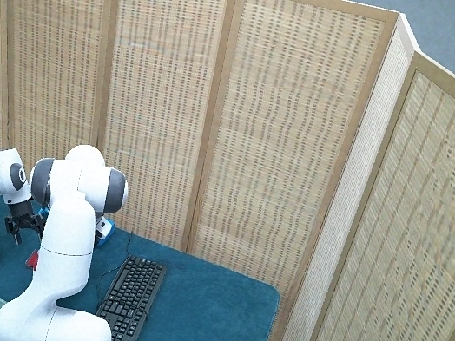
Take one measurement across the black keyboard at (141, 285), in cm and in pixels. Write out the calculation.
True span ≈ 15.8 cm
Opposite edges: (115, 275), (157, 292)
Apparent span = √((157 − 115)² + (292 − 275)²) = 45 px
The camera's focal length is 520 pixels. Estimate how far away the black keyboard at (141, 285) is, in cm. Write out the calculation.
Distance from the camera = focal length × true span ÷ apparent span = 520 × 15.8 ÷ 45 = 182.6 cm
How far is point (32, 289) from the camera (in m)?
1.09
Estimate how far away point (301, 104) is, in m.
1.82
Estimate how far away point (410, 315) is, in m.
1.13
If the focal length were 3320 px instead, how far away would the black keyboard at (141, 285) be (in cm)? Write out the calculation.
Distance from the camera = focal length × true span ÷ apparent span = 3320 × 15.8 ÷ 45 = 1165.7 cm
